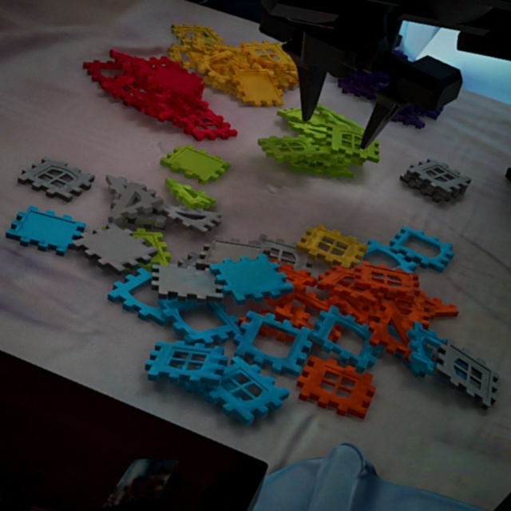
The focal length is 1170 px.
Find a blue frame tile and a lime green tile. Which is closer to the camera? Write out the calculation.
Blue frame tile: pixel (346, 322), depth ≈ 90.3 cm
Lime green tile: pixel (185, 160), depth ≈ 107.8 cm
Comparison: 90.3 < 107.8
Closer to the camera: blue frame tile
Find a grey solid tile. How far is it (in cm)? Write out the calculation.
Pixel: (173, 287)
Endpoints: (151, 279), (221, 288)
Apparent size = √((221 - 151)² + (288 - 279)²) = 71 px
True size ≈ 5.4 cm
Distance from the camera = focal length · true size / apparent size = 1170 · 5.4 / 71 = 89.0 cm
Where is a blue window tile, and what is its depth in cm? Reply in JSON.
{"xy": [235, 369], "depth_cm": 81.8}
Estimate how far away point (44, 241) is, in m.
0.907
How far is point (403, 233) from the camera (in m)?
1.063
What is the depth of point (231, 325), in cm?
87.1
